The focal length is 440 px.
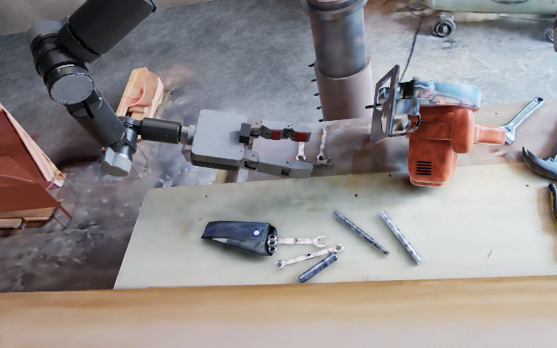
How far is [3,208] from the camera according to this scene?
2191 mm

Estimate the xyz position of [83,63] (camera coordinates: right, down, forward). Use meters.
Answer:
(-0.338, -0.192, 0.761)

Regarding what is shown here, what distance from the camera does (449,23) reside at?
249.8 cm

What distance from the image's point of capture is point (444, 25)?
2496 mm

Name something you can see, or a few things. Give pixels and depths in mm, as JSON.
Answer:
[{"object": "long flat wrench", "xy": [298, 242], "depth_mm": 954}, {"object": "dark blue tool pouch", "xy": [265, 237], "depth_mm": 953}, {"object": "orange circular saw", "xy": [447, 122], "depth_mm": 848}]

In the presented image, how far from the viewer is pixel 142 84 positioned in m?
2.499

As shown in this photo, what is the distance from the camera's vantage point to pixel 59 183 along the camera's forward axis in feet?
7.455

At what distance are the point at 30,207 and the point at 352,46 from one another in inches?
72.16

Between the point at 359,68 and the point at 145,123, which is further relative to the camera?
the point at 359,68

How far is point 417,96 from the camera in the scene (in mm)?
832

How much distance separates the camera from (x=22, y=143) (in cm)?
213.3

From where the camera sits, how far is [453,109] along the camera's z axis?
0.851 metres

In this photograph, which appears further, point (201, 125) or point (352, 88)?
point (352, 88)

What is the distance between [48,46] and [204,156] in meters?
0.355

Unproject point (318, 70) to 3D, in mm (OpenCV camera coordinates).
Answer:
(111, -291, 1233)

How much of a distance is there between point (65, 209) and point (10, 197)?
0.820ft

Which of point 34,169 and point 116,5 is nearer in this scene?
point 116,5

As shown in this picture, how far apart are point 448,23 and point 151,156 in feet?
5.974
